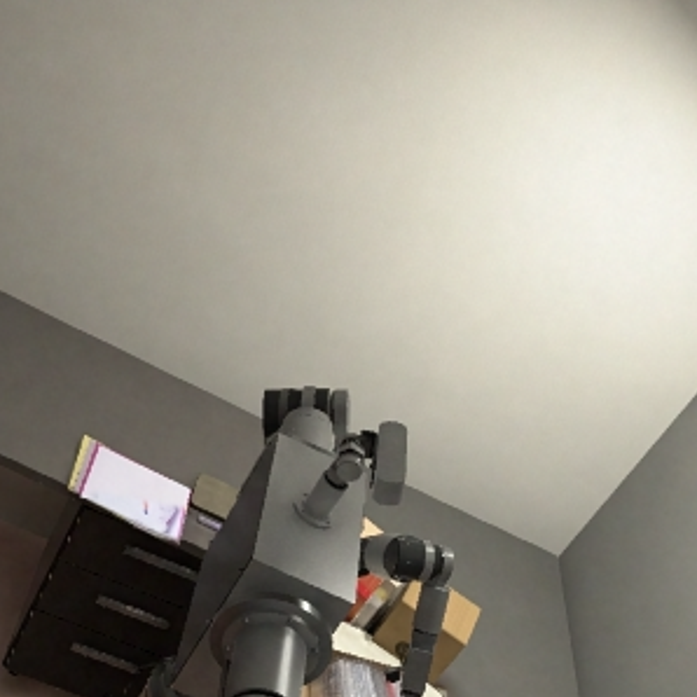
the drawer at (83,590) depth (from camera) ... 2.6m.
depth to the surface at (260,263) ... 2.9m.
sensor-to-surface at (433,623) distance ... 1.9m.
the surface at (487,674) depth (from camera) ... 2.6m.
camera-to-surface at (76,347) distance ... 2.9m.
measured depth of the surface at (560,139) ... 2.7m.
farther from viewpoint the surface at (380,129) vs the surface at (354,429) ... The surface at (354,429).
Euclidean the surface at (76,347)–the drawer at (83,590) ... 0.6m.
